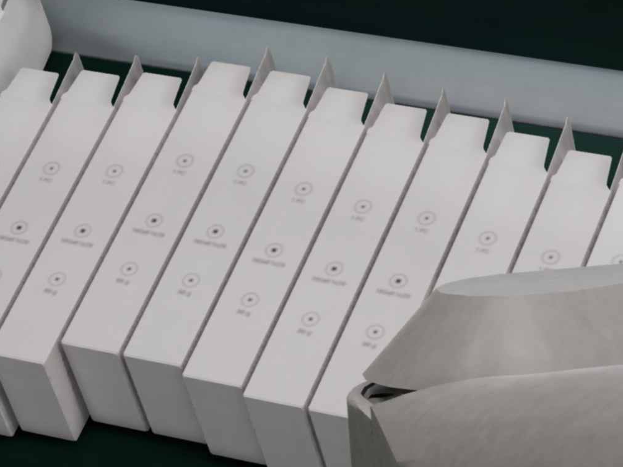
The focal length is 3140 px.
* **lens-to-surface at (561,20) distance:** 1.60 m.
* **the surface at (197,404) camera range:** 1.42 m.
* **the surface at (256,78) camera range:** 1.52 m.
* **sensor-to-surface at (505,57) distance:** 1.58 m.
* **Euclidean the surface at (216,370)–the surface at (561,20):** 0.31 m.
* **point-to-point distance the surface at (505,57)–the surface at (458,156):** 0.13 m.
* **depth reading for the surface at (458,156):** 1.46 m.
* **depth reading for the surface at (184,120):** 1.51 m.
